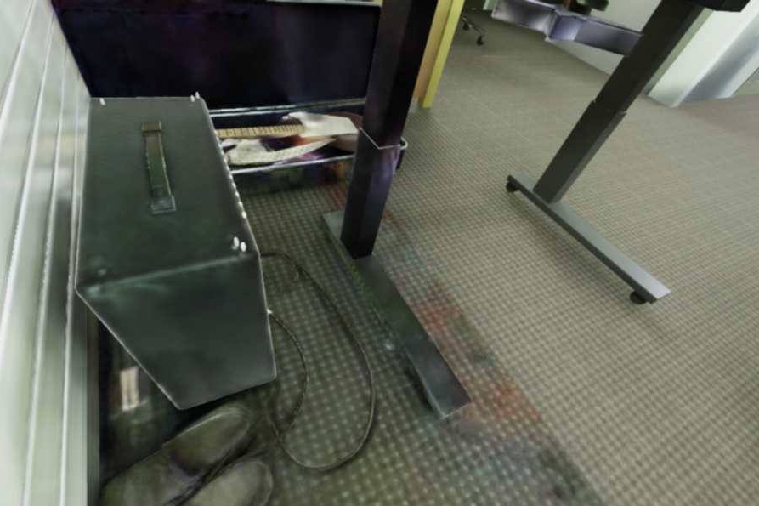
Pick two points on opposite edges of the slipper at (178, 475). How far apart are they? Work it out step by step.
Real size ≈ 9.8 cm
Edges: (161, 449), (189, 490)
Size in pixels = √((189 − 161)² + (490 − 449)²) = 50 px
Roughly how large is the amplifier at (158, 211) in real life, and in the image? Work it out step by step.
Real size ≈ 60.6 cm
Edges: (143, 97), (186, 408)
Size in pixels = √((186 − 143)² + (408 − 97)²) = 314 px
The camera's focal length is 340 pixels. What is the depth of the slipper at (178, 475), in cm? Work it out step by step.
Distance = focal length × real size ÷ size in pixels = 340 × 9.8 ÷ 50 = 66.6 cm
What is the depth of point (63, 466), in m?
0.431
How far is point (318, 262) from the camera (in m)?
1.036
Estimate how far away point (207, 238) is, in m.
0.460
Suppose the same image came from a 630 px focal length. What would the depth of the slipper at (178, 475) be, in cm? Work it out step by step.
Distance = focal length × real size ÷ size in pixels = 630 × 9.8 ÷ 50 = 123.5 cm
